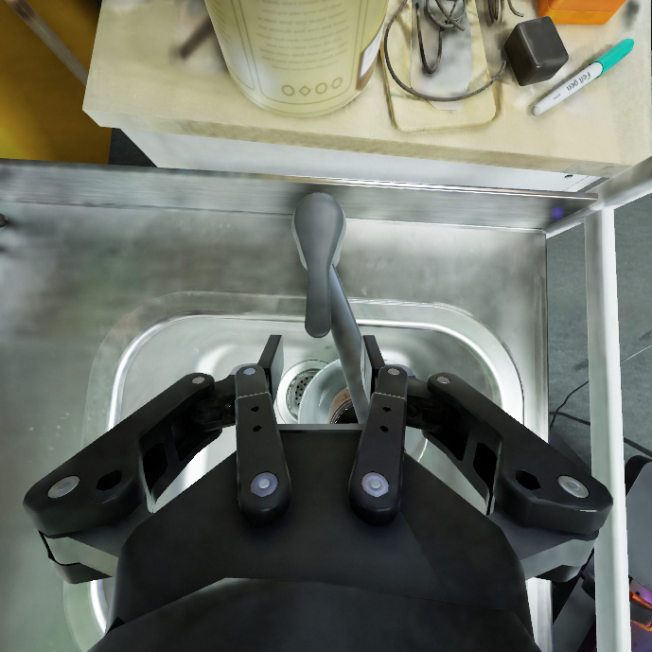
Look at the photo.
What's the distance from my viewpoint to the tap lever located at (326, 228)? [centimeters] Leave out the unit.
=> 20.5
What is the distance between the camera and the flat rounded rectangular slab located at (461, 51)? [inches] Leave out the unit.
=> 11.9
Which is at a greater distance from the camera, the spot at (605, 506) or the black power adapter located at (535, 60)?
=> black power adapter located at (535, 60)
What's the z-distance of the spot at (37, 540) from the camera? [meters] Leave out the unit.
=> 0.296
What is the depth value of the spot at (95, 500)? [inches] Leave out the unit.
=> 2.6
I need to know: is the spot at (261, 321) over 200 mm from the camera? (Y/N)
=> Y
